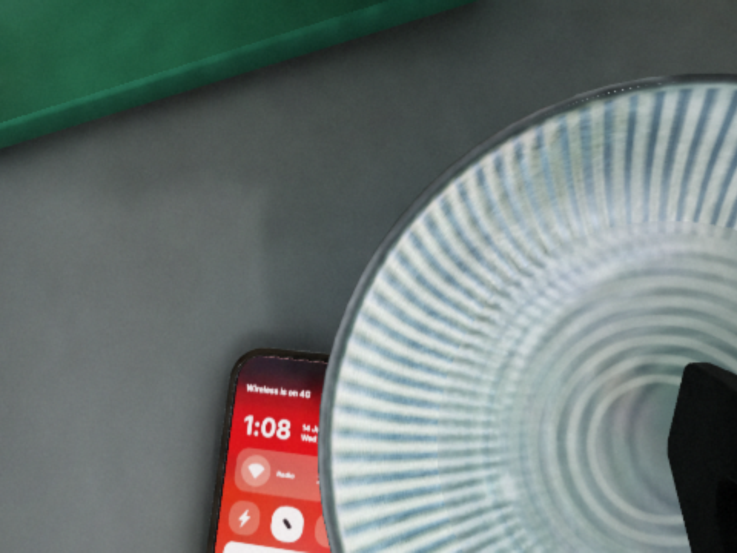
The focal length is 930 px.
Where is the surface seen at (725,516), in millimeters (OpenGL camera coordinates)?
(40, -27, -105)

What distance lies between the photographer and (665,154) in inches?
8.81

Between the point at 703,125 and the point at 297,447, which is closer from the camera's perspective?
the point at 703,125

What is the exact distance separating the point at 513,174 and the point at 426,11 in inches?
4.02

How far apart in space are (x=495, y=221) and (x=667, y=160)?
43 millimetres

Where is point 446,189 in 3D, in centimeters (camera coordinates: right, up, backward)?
(1.7, 1.9, -20.6)

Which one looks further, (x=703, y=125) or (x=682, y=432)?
(x=703, y=125)

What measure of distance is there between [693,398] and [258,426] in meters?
0.185

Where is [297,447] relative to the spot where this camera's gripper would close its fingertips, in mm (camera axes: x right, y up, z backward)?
(-16, -35, -160)

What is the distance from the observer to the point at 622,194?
23.7 cm

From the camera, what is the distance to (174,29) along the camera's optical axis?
0.301 meters

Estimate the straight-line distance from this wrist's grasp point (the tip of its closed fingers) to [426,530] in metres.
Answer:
0.126

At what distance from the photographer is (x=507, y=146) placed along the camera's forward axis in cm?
20.6

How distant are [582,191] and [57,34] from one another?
0.185 metres

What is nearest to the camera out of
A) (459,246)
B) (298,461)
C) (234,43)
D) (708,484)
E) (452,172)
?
(708,484)

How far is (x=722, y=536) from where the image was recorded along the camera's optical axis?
0.340 ft

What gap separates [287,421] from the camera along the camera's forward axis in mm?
278

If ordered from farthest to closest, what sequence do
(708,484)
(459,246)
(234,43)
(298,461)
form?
1. (234,43)
2. (298,461)
3. (459,246)
4. (708,484)

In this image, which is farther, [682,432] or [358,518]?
[358,518]

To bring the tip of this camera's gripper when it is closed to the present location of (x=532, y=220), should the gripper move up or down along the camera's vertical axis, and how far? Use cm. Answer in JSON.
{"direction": "up", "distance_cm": 3.0}

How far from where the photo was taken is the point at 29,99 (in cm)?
30.6

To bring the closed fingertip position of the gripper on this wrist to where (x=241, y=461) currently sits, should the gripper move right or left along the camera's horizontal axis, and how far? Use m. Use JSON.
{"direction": "left", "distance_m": 0.033}

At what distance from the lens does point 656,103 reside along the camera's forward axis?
20.4 cm

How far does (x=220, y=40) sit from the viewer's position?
0.297 m

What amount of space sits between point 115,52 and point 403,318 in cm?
14.7

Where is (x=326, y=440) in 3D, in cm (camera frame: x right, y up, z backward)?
(-0.9, -3.5, -19.8)
